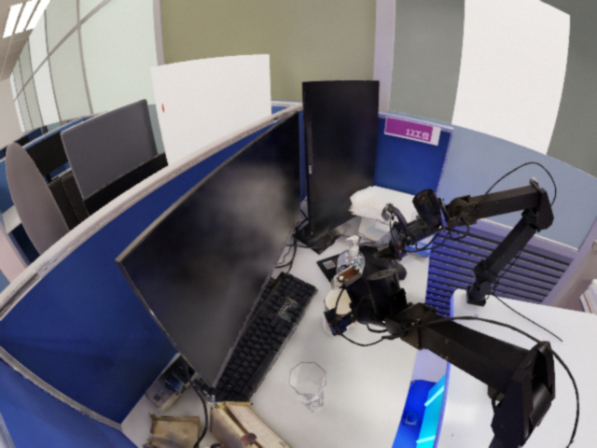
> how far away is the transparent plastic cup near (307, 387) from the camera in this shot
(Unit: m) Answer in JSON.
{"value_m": 0.537}
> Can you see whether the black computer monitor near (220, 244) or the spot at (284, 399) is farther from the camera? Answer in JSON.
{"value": "spot at (284, 399)"}
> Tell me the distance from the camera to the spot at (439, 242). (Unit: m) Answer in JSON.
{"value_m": 1.138}
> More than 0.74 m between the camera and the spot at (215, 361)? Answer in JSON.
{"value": false}
